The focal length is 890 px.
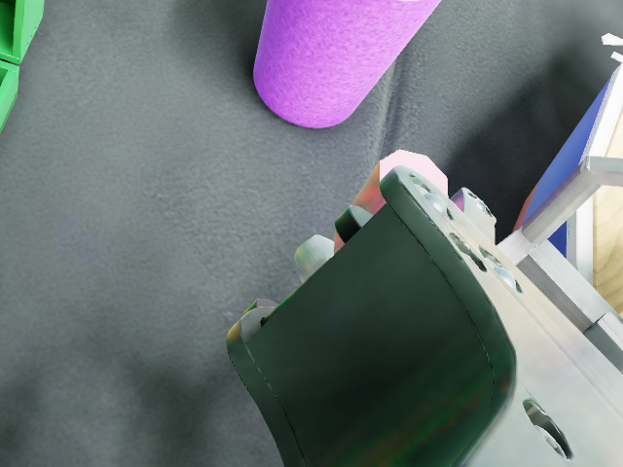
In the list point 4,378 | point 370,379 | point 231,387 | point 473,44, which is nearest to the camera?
point 370,379

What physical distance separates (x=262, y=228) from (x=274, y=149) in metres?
0.037

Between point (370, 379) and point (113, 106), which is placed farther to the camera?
point (113, 106)

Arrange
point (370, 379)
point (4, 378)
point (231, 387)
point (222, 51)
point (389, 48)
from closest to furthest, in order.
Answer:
point (370, 379) → point (4, 378) → point (231, 387) → point (389, 48) → point (222, 51)

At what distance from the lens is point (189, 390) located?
0.283m

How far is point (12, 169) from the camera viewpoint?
30.4cm

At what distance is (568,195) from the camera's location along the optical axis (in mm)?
196

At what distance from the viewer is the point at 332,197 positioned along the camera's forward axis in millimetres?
340

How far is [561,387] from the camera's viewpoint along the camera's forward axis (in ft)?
0.234

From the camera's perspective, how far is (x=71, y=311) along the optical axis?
0.932 ft

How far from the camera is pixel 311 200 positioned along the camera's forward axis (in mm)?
337

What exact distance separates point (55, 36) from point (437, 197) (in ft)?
0.930

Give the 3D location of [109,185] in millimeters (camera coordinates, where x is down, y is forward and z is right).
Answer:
(-17, 313, -71)

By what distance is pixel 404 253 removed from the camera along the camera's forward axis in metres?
0.082

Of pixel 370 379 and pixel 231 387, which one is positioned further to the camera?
pixel 231 387

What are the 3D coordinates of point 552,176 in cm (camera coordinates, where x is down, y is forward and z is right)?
(-2.1, 32.6, 8.8)

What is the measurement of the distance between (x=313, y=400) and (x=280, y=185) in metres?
0.255

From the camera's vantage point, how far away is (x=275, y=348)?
0.088m

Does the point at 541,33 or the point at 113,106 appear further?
the point at 541,33

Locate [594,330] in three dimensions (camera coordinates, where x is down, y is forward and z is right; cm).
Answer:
(1.5, 13.3, 4.2)

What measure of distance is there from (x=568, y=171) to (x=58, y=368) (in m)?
0.176

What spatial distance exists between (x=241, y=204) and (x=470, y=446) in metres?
0.278

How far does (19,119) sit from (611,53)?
11.38 inches
